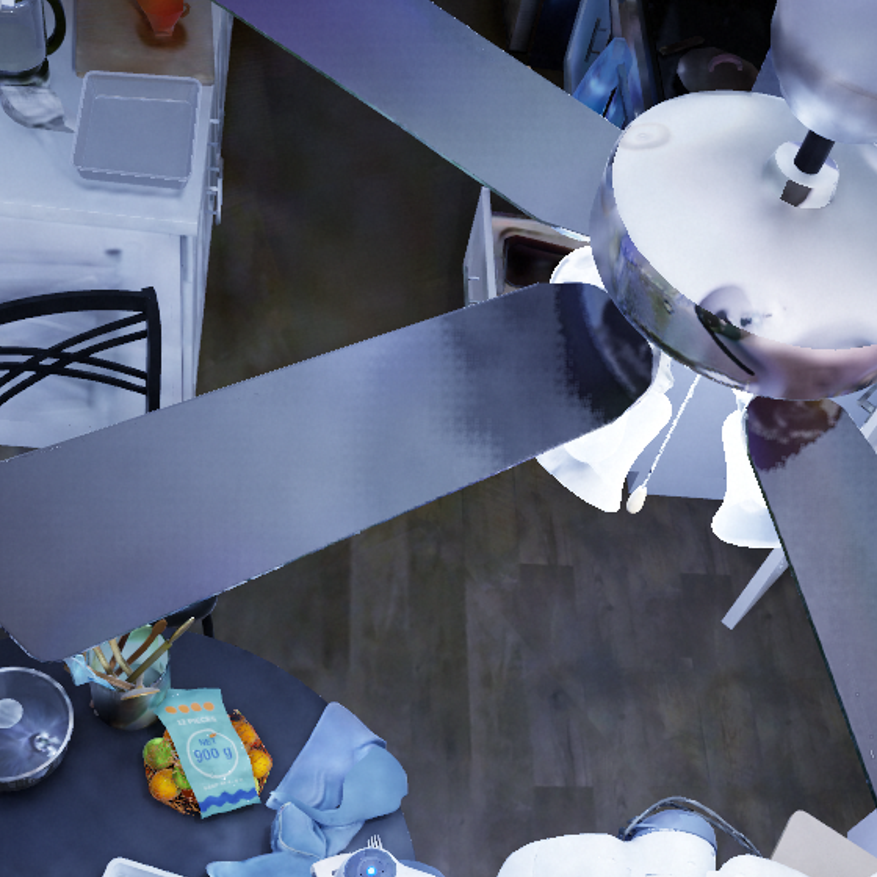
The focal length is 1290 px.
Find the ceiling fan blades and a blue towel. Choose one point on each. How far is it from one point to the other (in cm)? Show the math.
Ceiling fan blades: pixel (166, 494), depth ≈ 89.1 cm
Blue towel: pixel (301, 799), depth ≈ 223.0 cm
Offset across the image ≈ 53.4 cm
Depth offset = 223.0 − 89.1 = 133.9 cm
Distance = √(offset across the image² + depth offset²) = √(53.4² + 133.9²) = 144.2 cm
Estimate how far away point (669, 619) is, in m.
3.48
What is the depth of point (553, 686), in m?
3.29
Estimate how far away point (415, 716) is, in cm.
316.3
